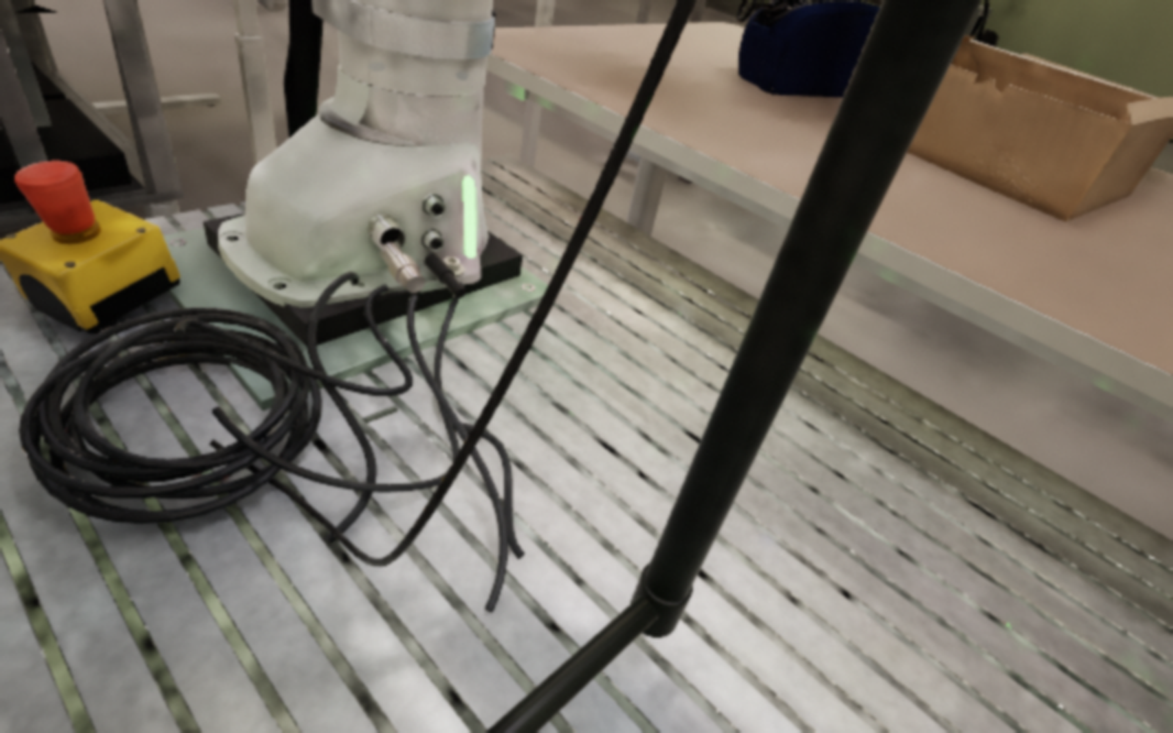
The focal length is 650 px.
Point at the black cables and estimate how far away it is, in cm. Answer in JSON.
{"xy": [182, 328], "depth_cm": 36.8}
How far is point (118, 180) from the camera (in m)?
1.76
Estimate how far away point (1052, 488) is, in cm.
51.3
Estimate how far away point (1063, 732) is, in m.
0.35
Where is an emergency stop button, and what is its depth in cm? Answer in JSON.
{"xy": [107, 264], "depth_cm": 44.5}
